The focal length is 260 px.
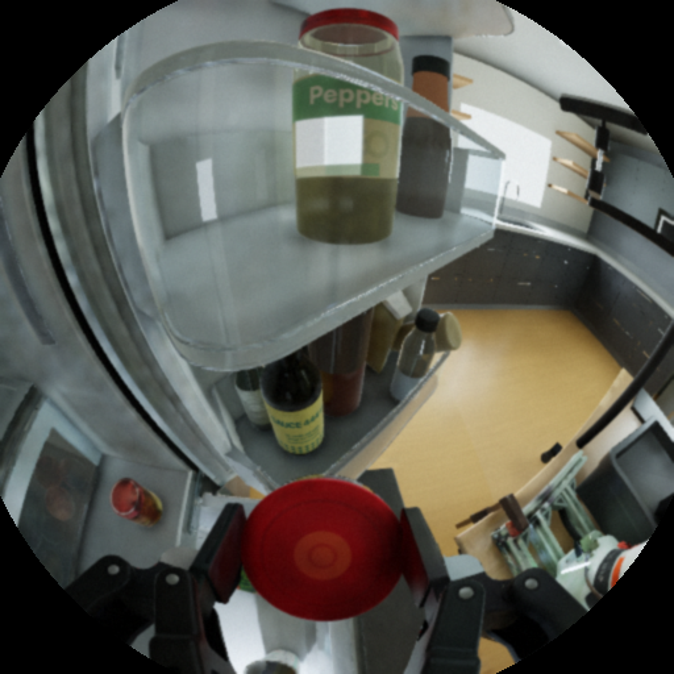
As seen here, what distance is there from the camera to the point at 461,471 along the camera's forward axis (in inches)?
43.70

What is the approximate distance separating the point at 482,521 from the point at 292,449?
0.437 metres

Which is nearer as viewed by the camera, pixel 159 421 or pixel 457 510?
pixel 159 421

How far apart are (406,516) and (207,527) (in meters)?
0.487

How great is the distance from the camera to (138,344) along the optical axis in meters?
0.162

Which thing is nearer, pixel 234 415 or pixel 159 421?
pixel 159 421

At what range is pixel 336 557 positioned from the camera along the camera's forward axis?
69 millimetres

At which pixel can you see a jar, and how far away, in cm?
(141, 499), 22.2 cm

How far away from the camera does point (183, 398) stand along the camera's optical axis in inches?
6.54

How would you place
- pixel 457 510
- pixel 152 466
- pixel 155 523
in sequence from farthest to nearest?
pixel 457 510 → pixel 152 466 → pixel 155 523

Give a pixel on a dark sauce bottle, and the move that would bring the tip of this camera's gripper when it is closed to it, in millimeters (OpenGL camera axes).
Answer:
[285, 388], offset (-42, 25, -142)

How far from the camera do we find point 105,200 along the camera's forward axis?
0.239 ft

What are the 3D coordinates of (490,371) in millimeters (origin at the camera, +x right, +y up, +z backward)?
(1136, -258, -1656)

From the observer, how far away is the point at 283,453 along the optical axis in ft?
1.051

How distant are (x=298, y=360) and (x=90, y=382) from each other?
9.13 inches

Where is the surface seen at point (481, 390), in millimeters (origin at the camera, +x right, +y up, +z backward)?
(979, -362, -1530)

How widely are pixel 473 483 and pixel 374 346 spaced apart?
3.849 feet

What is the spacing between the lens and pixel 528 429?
1.252m

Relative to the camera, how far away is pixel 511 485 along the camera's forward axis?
3.284 ft
